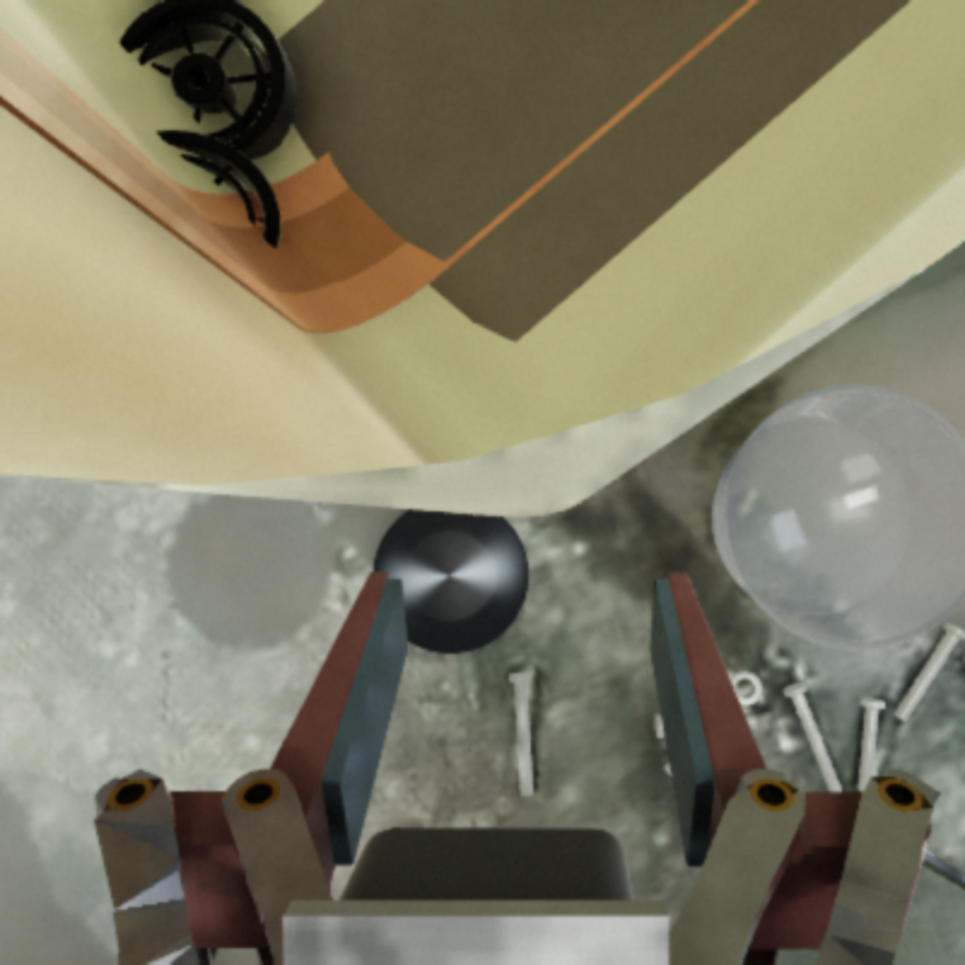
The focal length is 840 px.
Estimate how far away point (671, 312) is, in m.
0.256
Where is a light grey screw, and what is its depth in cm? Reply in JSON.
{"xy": [802, 708], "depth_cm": 24.6}
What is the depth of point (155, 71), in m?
0.249
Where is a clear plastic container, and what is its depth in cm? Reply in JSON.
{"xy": [843, 505], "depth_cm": 25.3}
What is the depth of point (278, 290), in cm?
22.4
